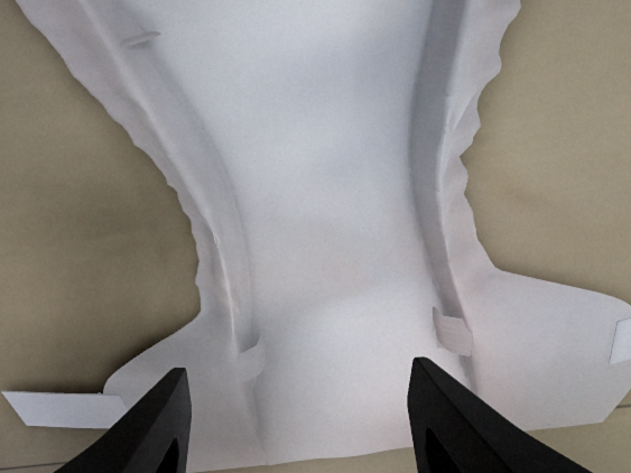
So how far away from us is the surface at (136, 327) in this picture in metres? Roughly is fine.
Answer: About 0.21 m from the camera.
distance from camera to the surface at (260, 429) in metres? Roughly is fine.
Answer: 0.24 m, roughly.
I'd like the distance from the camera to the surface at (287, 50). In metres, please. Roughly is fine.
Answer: It's roughly 0.15 m from the lens.
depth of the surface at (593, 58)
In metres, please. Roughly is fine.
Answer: Depth: 0.16 m.
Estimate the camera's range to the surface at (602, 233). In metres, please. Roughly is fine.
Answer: The depth is 0.20 m.
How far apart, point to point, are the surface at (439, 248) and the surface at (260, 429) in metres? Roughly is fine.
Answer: About 0.13 m, straight-line.
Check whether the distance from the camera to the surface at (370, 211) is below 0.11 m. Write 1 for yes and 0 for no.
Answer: 0
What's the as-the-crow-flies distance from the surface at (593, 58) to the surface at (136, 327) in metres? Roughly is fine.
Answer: roughly 0.19 m
